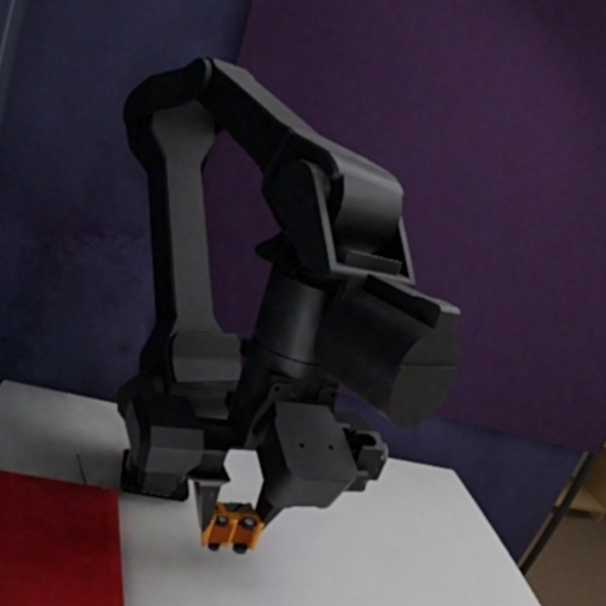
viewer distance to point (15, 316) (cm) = 57.9
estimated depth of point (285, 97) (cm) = 57.4
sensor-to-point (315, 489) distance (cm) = 29.7
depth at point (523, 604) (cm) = 47.7
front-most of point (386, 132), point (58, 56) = point (58, 56)
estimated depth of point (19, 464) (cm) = 43.2
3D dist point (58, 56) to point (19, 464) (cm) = 43.1
